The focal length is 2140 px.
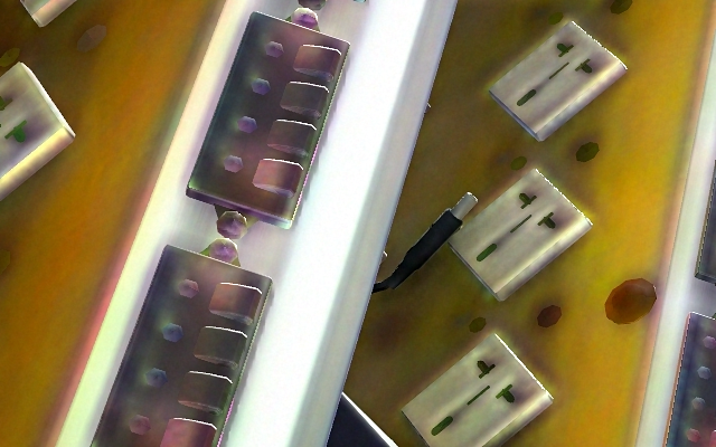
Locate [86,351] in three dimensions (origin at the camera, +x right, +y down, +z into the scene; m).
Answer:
(-0.061, 0.029, 0.485)

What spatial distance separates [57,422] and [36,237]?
0.216 ft

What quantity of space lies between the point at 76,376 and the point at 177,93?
86mm

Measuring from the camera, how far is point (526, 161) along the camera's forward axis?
2.675ft

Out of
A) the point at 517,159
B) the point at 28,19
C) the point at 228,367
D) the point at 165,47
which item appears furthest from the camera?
the point at 517,159

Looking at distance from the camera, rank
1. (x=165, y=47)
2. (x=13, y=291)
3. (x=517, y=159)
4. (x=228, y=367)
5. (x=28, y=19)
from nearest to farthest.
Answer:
(x=228, y=367)
(x=13, y=291)
(x=165, y=47)
(x=28, y=19)
(x=517, y=159)

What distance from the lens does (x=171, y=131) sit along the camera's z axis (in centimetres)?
52.4

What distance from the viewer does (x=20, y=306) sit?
510 mm

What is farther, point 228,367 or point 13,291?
point 13,291

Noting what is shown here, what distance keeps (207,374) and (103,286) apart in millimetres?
41

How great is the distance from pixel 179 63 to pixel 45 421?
10.9cm

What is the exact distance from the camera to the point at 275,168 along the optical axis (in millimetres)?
507

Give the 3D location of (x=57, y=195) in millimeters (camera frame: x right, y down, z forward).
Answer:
(-74, -7, 532)

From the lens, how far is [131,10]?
0.569 metres

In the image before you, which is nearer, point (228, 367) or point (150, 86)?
point (228, 367)

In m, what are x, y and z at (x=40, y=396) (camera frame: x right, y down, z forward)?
(-0.072, 0.039, 0.484)

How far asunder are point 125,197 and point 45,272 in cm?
2.6

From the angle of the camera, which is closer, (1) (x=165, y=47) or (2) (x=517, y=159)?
(1) (x=165, y=47)

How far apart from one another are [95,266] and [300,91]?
0.217 ft

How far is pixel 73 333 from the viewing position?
1.615 ft

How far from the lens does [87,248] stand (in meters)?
0.511

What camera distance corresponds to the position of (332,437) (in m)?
0.661

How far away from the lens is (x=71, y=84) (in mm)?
561
